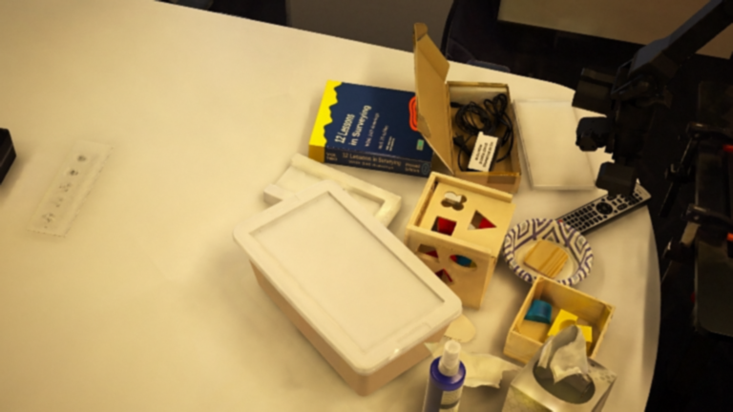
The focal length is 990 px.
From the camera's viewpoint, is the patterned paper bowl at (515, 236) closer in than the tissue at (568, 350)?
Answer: Nope
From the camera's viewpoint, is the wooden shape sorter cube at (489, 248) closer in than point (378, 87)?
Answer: Yep
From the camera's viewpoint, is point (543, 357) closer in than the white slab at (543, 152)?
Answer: Yep
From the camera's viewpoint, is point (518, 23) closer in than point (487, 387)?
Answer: Nope
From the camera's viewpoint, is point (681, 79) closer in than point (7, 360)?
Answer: Nope
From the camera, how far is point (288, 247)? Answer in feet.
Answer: About 5.1 feet.
